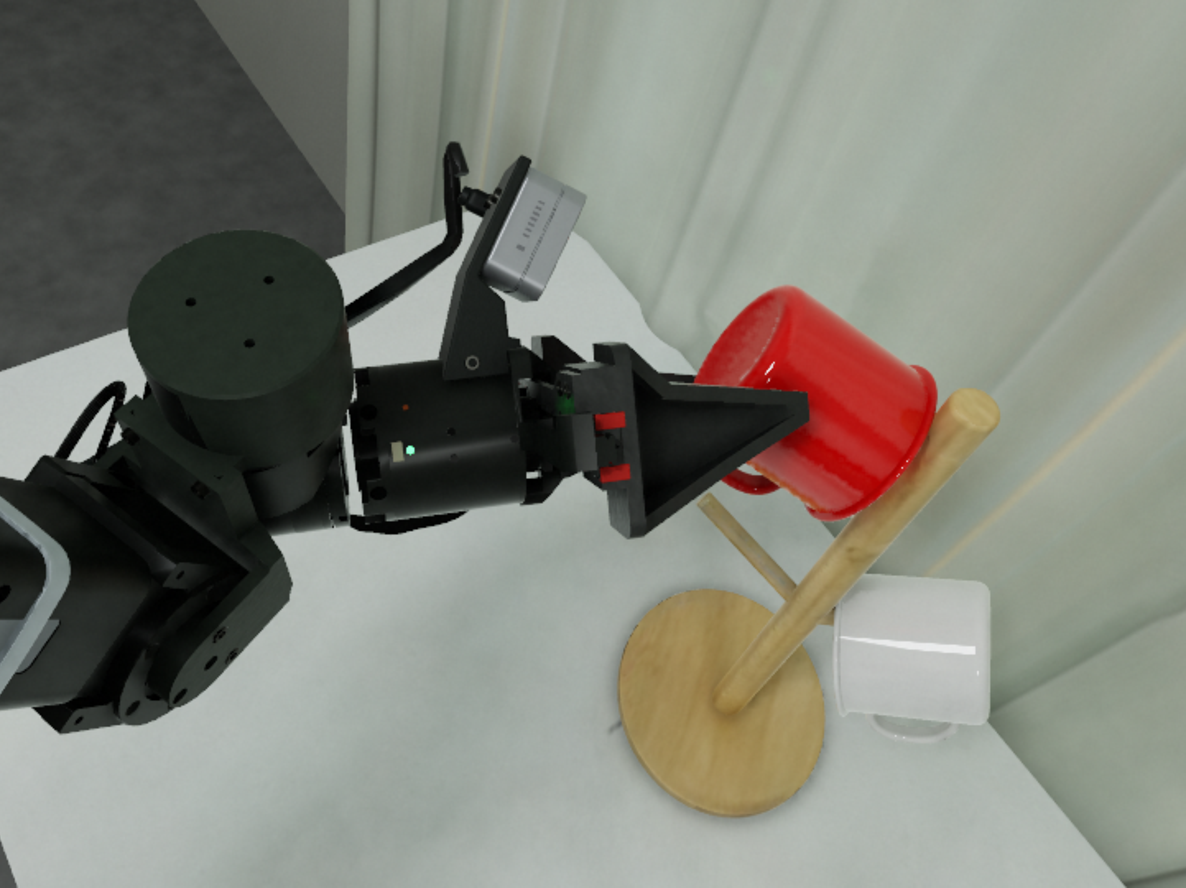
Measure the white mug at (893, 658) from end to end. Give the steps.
True span ≈ 6.8 cm
Endpoints: (832, 658), (989, 658)
Apparent span = 989 − 832 = 157 px
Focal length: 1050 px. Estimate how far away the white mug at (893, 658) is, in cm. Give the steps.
Depth = focal length × true span ÷ apparent span = 1050 × 6.8 ÷ 157 = 45.5 cm
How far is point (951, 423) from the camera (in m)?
0.376
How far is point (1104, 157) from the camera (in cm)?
45.9
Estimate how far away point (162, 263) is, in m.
0.313
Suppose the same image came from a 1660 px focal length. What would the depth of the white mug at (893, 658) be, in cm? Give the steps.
Depth = focal length × true span ÷ apparent span = 1660 × 6.8 ÷ 157 = 71.9 cm
